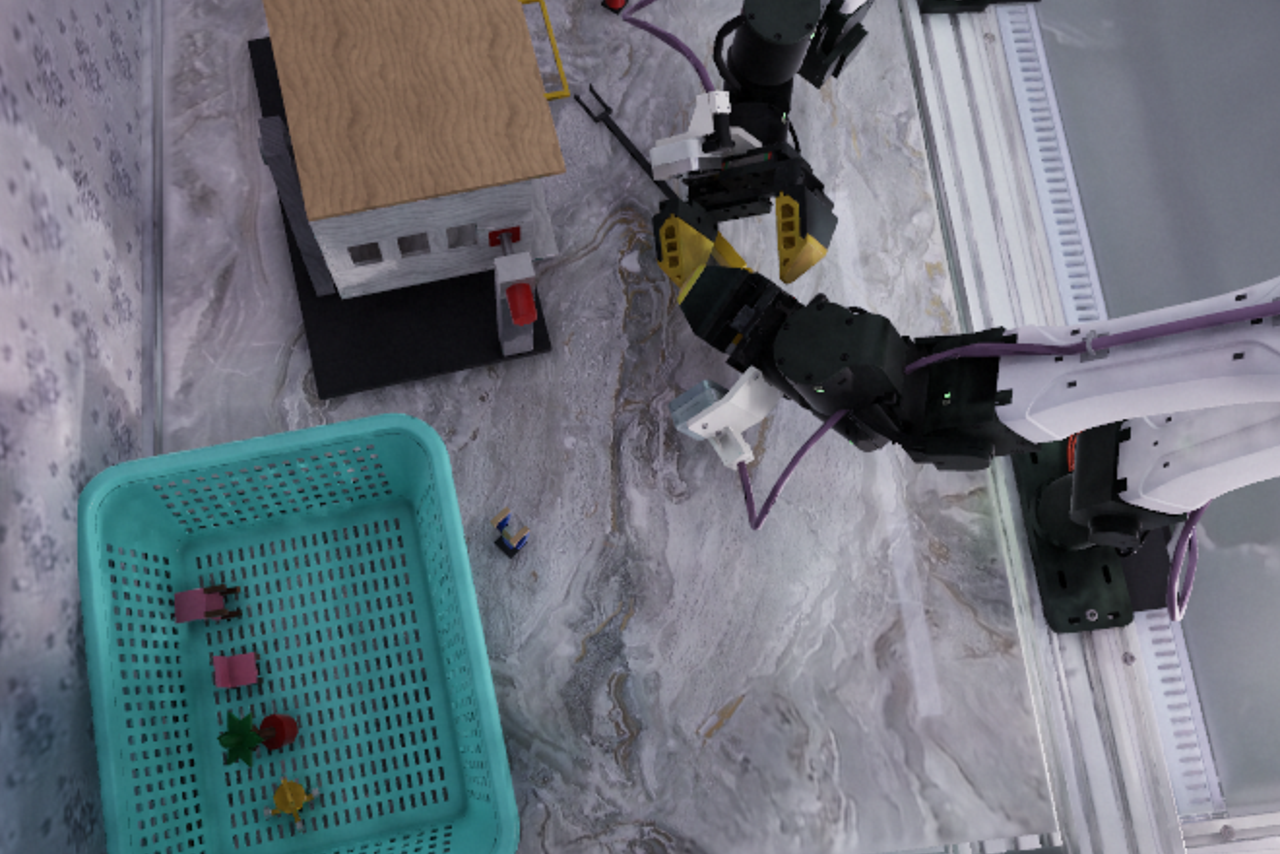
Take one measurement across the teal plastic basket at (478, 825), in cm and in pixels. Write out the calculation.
True span: about 27.0 cm
Edges: (93, 724), (486, 649)
Span in pixels = sqrt((486 - 93)^2 + (724 - 649)^2) = 400 px
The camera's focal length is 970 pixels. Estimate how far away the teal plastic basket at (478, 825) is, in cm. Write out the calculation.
Distance from the camera = focal length * true span / span in pixels = 970 * 27.0 / 400 = 65.5 cm
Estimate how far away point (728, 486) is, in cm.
84.2
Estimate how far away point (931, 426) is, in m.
0.638
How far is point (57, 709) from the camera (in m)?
0.638
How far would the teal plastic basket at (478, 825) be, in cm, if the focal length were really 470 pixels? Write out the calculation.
Distance from the camera = focal length * true span / span in pixels = 470 * 27.0 / 400 = 31.7 cm
